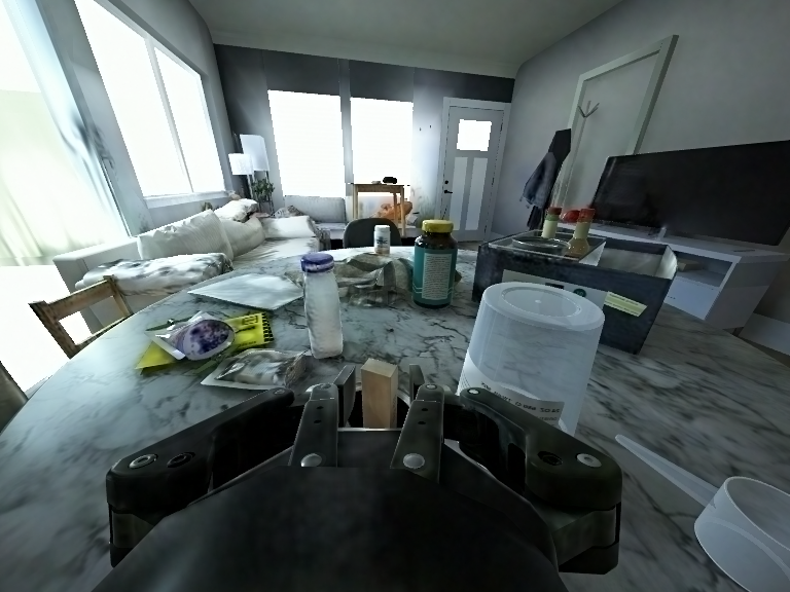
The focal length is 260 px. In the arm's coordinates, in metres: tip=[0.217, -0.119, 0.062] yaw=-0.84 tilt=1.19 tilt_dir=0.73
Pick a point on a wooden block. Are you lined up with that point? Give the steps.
Wooden block: at (380, 417)
Where the gripper would land, going straight down: (383, 449)
Error right in the image ≈ -0.004 m
Error up in the image ≈ 0.018 m
Image right, in the arm's axes = (cos(yaw), sin(yaw)) = (cos(-0.84), sin(-0.84)) = (0.667, -0.745)
Image up, in the arm's axes = (-sin(yaw), cos(yaw)) = (0.745, 0.667)
Move = error right * image right + error up * image up = -0.004 * (0.667, -0.745) + 0.018 * (0.745, 0.667) = (0.011, 0.015) m
Goal = tip + move = (0.217, -0.119) + (0.011, 0.015) = (0.228, -0.104) m
Length of the move = sqrt(0.011^2 + 0.015^2) = 0.019 m
Lined up (within 0.02 m)? 0.019 < 0.02, so yes
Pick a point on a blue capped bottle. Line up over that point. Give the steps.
Blue capped bottle: at (328, 343)
Where the gripper would land, going straight down: (383, 449)
Error right in the image ≈ -0.080 m
Error up in the image ≈ 0.155 m
Image right, in the arm's axes = (cos(yaw), sin(yaw)) = (cos(-0.84), sin(-0.84)) = (0.667, -0.745)
Image up, in the arm's axes = (-sin(yaw), cos(yaw)) = (0.745, 0.667)
Move = error right * image right + error up * image up = -0.080 * (0.667, -0.745) + 0.155 * (0.745, 0.667) = (0.062, 0.163) m
Goal = tip + move = (0.217, -0.119) + (0.062, 0.163) = (0.279, 0.044) m
Length of the move = sqrt(0.062^2 + 0.163^2) = 0.174 m
Lined up before moving (within 0.02 m)? 0.174 >= 0.02, so no
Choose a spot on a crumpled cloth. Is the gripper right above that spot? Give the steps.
Crumpled cloth: at (352, 279)
Where the gripper would land, going straight down: (383, 449)
Error right in the image ≈ -0.085 m
Error up in the image ≈ 0.389 m
Image right, in the arm's axes = (cos(yaw), sin(yaw)) = (cos(-0.84), sin(-0.84)) = (0.667, -0.745)
Image up, in the arm's axes = (-sin(yaw), cos(yaw)) = (0.745, 0.667)
Move = error right * image right + error up * image up = -0.085 * (0.667, -0.745) + 0.389 * (0.745, 0.667) = (0.233, 0.323) m
Goal = tip + move = (0.217, -0.119) + (0.233, 0.323) = (0.450, 0.204) m
Length of the move = sqrt(0.233^2 + 0.323^2) = 0.398 m
Lined up (within 0.02 m)? 0.398 >= 0.02, so no
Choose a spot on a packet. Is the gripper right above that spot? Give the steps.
Packet: at (268, 366)
Where the gripper would land, going straight down: (383, 449)
Error right in the image ≈ -0.139 m
Error up in the image ≈ 0.111 m
Image right, in the arm's axes = (cos(yaw), sin(yaw)) = (cos(-0.84), sin(-0.84)) = (0.667, -0.745)
Image up, in the arm's axes = (-sin(yaw), cos(yaw)) = (0.745, 0.667)
Move = error right * image right + error up * image up = -0.139 * (0.667, -0.745) + 0.111 * (0.745, 0.667) = (-0.010, 0.178) m
Goal = tip + move = (0.217, -0.119) + (-0.010, 0.178) = (0.207, 0.059) m
Length of the move = sqrt((-0.010)^2 + 0.178^2) = 0.178 m
Lined up (within 0.02 m)? 0.178 >= 0.02, so no
